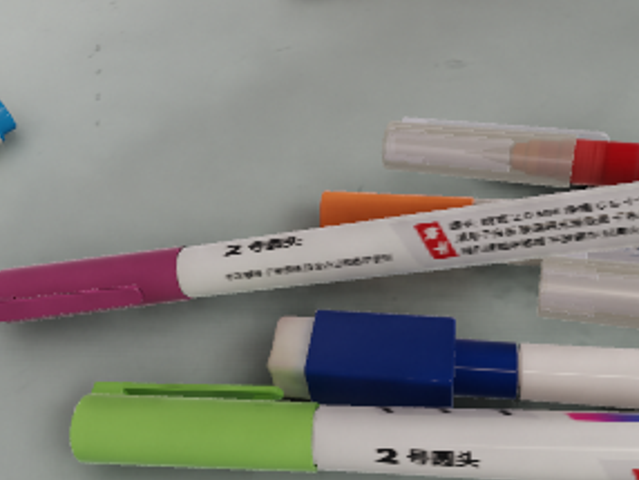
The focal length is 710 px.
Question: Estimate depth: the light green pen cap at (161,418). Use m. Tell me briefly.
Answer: Somewhere near 0.112 metres.

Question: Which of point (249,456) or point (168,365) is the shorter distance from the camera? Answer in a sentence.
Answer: It's point (249,456).

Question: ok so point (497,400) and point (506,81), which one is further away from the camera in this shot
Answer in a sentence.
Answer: Point (506,81) is farther.

